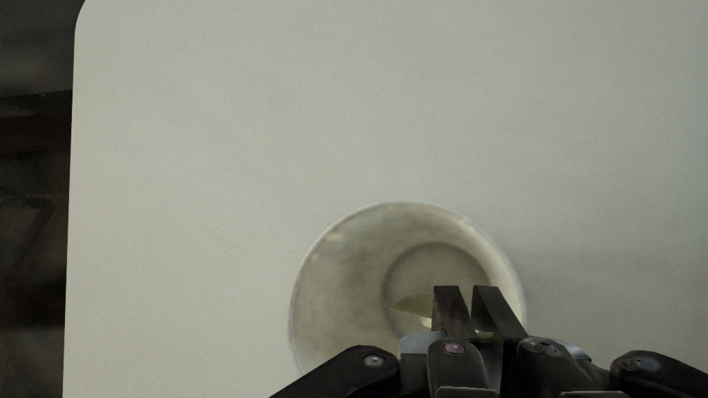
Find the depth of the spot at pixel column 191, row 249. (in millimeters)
344 millimeters
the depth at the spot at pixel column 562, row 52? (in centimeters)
29.7 centimeters
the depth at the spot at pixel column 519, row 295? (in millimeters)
182 millimeters
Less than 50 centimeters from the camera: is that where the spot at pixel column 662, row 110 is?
Yes
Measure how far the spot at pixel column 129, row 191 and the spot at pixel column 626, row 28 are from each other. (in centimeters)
31.5 centimeters
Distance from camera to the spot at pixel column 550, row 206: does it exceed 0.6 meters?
No
